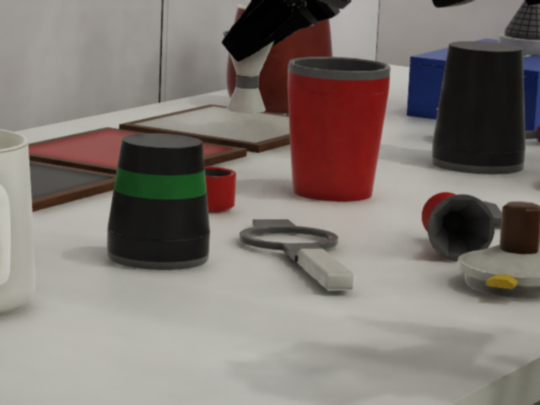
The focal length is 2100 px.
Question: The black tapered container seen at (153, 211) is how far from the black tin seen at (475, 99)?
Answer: approx. 1.4 ft

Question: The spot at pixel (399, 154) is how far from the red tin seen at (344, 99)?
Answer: approx. 0.7 ft

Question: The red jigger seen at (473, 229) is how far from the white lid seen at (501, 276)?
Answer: approx. 0.4 ft

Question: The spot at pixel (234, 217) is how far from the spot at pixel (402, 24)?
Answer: approx. 2.7 ft

